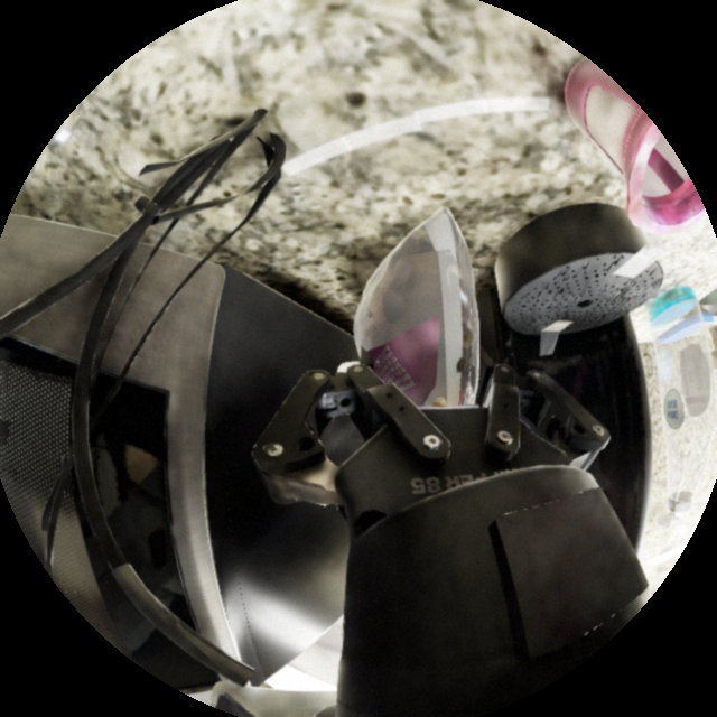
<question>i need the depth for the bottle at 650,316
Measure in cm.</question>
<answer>15.3 centimeters</answer>
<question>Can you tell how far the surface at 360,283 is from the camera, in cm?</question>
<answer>18.0 centimeters</answer>
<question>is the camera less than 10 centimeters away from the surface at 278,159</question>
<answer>yes</answer>
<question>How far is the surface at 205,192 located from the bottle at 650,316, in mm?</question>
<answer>398 millimeters</answer>
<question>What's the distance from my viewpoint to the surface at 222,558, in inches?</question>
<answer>3.3 inches</answer>
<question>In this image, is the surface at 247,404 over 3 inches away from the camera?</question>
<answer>yes</answer>
